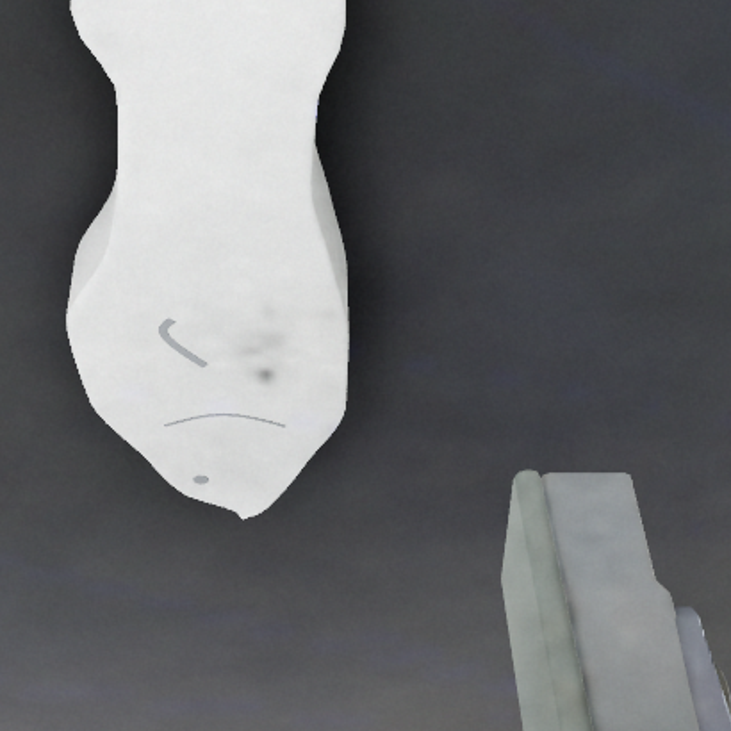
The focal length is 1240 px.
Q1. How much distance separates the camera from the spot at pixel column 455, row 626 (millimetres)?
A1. 247 millimetres.

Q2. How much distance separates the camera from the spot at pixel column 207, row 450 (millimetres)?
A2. 172 millimetres.

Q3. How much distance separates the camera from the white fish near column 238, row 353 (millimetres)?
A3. 155 millimetres.

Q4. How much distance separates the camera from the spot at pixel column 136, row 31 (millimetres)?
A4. 117 millimetres.

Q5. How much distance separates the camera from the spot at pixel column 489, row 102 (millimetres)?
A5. 141 millimetres.

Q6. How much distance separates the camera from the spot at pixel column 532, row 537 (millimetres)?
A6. 121 millimetres.

